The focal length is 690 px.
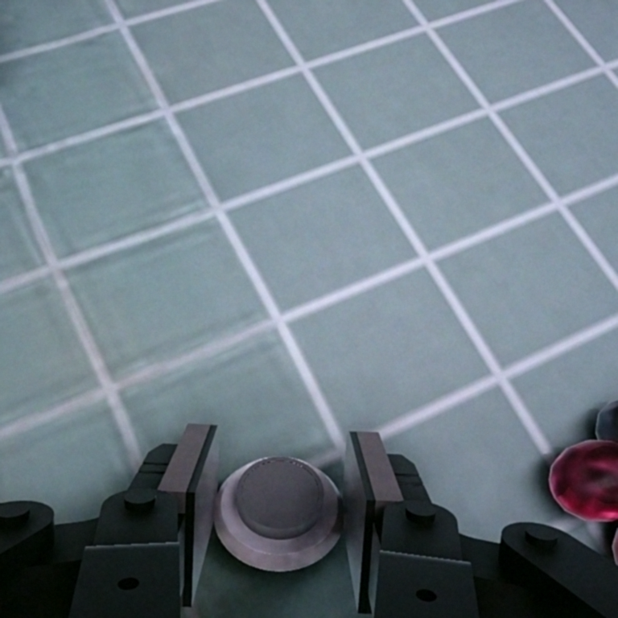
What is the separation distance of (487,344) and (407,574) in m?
0.108

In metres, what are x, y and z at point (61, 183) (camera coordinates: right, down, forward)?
(-0.071, -0.036, 0.198)

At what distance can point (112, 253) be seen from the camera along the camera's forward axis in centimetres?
18.9

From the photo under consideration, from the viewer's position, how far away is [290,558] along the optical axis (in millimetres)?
144

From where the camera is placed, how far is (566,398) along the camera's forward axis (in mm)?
181

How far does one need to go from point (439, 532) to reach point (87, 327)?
11.0 centimetres

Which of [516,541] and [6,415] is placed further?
[6,415]

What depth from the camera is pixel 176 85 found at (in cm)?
21.6

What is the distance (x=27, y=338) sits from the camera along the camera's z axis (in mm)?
177

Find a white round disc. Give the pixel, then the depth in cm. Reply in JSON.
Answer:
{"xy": [296, 524], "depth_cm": 14.5}

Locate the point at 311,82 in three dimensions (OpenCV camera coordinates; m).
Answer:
(0.001, -0.072, 0.221)

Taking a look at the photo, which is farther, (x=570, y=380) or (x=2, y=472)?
(x=570, y=380)

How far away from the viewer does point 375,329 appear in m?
0.186

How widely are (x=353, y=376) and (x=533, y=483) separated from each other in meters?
0.052

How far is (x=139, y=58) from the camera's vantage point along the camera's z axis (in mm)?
220

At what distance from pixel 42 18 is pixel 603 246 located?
0.190m

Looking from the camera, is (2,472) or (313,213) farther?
(313,213)

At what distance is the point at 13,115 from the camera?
8.13 inches
